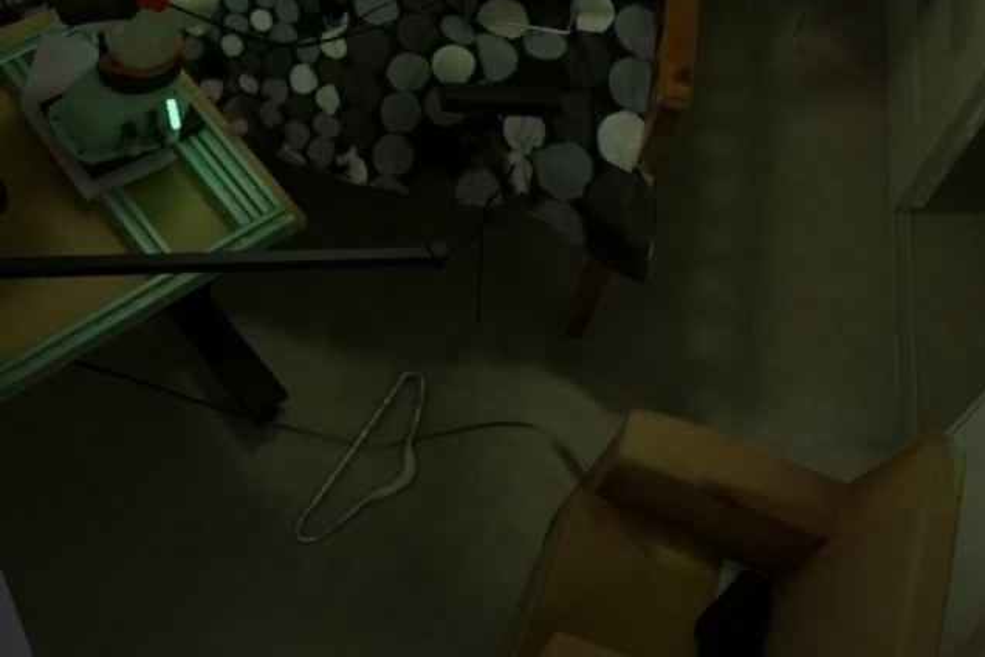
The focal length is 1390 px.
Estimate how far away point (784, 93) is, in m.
3.846
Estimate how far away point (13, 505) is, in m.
2.775
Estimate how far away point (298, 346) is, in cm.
310.3
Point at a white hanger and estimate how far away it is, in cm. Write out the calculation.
Pixel: (408, 474)
Endpoints: (350, 449), (402, 487)
Apparent size = √((402 - 350)² + (487 - 449)²) = 64 px
Actual size ≈ 13.8 cm
Depth = focal length · actual size / apparent size = 1390 · 13.8 / 64 = 299.7 cm
